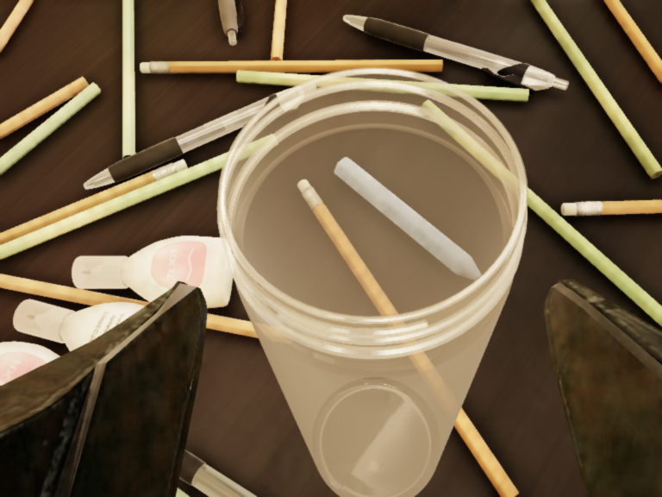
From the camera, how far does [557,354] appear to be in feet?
0.47

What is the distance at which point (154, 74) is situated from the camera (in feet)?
1.32

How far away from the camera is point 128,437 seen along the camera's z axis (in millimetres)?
109

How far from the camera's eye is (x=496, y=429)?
0.28m

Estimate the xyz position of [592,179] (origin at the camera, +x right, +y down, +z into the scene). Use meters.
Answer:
(0.140, -0.037, 0.344)

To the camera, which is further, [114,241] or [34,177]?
[34,177]

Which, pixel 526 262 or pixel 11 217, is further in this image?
pixel 11 217

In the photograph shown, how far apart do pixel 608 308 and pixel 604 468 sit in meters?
0.03

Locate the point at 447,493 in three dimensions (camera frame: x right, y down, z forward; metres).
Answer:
(0.050, 0.104, 0.272)

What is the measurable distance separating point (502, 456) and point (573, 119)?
19.5 cm

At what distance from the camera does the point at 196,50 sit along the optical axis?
0.41 meters

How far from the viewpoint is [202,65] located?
0.39 metres

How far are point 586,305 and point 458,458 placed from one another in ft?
0.57

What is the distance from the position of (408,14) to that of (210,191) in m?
0.18

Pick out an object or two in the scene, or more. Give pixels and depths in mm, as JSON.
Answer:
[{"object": "green pencil", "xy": [575, 239], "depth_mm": 319}, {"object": "clear plastic jar", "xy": [378, 278], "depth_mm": 205}, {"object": "tan pencil", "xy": [331, 64], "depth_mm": 388}]

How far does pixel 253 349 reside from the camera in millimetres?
310

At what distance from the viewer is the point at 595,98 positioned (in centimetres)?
37.0

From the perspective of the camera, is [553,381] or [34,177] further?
[34,177]
